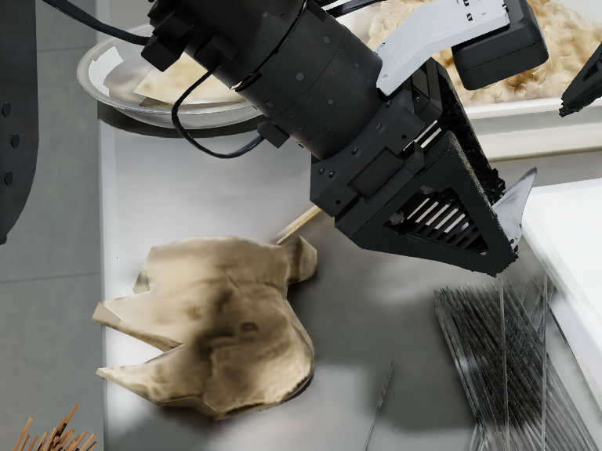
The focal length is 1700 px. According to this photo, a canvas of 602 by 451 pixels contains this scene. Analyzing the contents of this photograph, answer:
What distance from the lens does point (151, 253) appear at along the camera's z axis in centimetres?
115.6

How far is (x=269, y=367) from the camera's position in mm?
1043

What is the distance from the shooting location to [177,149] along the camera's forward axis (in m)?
1.368

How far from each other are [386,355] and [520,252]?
0.159 m

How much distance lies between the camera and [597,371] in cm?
106.0

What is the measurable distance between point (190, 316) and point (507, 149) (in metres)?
0.332

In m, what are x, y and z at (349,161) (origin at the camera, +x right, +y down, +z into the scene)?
(0.023, -0.030, 0.785)

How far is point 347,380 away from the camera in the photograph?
106.7 centimetres

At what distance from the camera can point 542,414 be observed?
100.9 cm

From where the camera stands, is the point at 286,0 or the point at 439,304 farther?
the point at 439,304

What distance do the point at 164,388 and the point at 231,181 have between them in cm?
29.0

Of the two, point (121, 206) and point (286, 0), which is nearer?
point (286, 0)

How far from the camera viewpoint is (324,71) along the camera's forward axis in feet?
2.589

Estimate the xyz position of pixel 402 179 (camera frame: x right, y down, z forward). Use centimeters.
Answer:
(4.7, -2.1, 78.3)

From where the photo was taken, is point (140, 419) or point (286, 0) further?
point (140, 419)

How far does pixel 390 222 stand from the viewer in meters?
0.796

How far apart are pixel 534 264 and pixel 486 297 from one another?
56mm

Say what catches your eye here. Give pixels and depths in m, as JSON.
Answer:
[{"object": "beige jagged chunk", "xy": [211, 322], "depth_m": 1.081}, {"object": "skewer", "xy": [543, 411], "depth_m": 1.012}]
